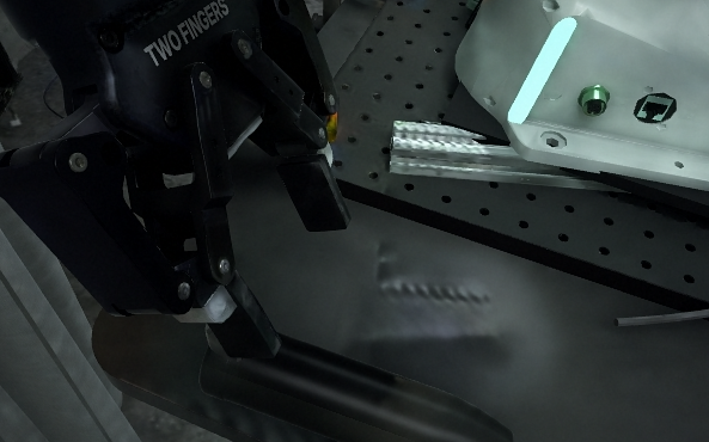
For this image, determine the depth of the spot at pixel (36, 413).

The photo places the spot at pixel (36, 413) at a depth of 83.4cm.

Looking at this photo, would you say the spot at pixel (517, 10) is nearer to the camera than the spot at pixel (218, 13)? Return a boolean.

false

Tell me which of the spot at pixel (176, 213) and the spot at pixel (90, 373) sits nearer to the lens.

Between the spot at pixel (90, 373) and the spot at pixel (176, 213), the nearer to the camera turns out to be the spot at pixel (176, 213).

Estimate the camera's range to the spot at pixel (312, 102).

The distance from the camera to the spot at pixel (312, 102) is 25.5cm.

